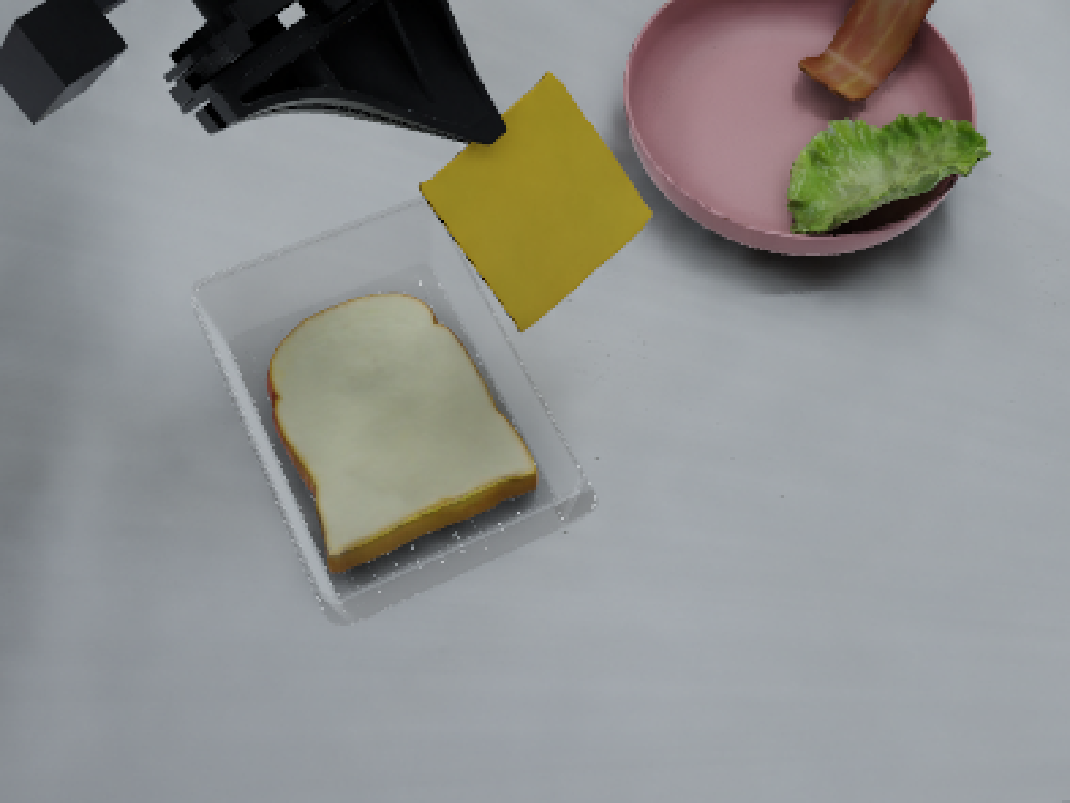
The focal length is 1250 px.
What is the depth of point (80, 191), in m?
0.72
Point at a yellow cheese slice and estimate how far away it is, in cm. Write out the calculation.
Position in the image: (575, 194)
Edge pixels: (494, 142), (589, 274)
Apparent size = sqrt((589 - 494)**2 + (274 - 142)**2) = 163 px
Physical size ~ 7.4 cm
Distance from the camera = focal length * physical size / apparent size = 1250 * 7.4 / 163 = 56.7 cm
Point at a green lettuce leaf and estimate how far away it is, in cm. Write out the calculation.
Position in the image: (894, 153)
Edge pixels: (787, 193), (965, 121)
Apparent size = sqrt((965 - 787)**2 + (193 - 121)**2) = 192 px
Physical size ~ 10.7 cm
Distance from the camera = focal length * physical size / apparent size = 1250 * 10.7 / 192 = 69.7 cm
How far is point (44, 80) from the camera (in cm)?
42.5
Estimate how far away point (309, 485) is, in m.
0.62
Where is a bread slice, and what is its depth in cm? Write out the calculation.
Position in the image: (401, 417)
Edge pixels: (291, 458), (481, 377)
Apparent size = sqrt((481 - 291)**2 + (458 - 377)**2) = 207 px
Physical size ~ 10.3 cm
Distance from the camera = focal length * physical size / apparent size = 1250 * 10.3 / 207 = 62.2 cm
